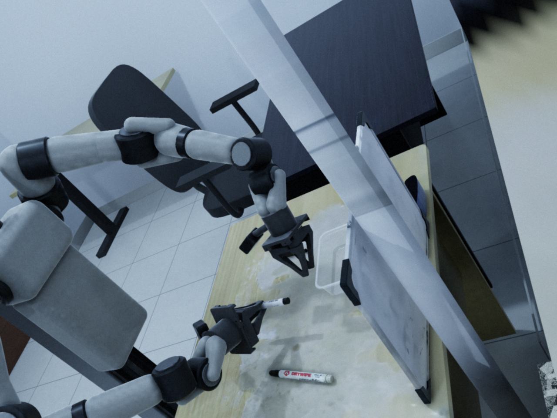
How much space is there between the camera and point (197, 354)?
3.398ft

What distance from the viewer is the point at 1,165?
1187 mm

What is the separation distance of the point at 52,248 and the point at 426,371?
794 millimetres

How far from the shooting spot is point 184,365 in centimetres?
96.1

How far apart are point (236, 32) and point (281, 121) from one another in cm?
132.0

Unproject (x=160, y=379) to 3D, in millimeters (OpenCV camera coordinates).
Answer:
(-199, 286, 945)

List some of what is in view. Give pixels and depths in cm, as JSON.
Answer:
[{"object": "white marker", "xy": [317, 377], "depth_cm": 103.1}]

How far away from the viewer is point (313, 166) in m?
1.618

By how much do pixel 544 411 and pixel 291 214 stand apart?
98.1 cm

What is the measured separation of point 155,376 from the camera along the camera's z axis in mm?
949

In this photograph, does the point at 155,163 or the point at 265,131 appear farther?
the point at 265,131

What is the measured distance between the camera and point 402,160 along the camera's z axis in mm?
1380

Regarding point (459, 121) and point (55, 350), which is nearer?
point (55, 350)

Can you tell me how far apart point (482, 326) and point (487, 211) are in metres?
0.580

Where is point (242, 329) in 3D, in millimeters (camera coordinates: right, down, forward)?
(-68, 228, 1063)

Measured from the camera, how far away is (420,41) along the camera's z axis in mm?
1776

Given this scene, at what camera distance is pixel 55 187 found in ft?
4.131
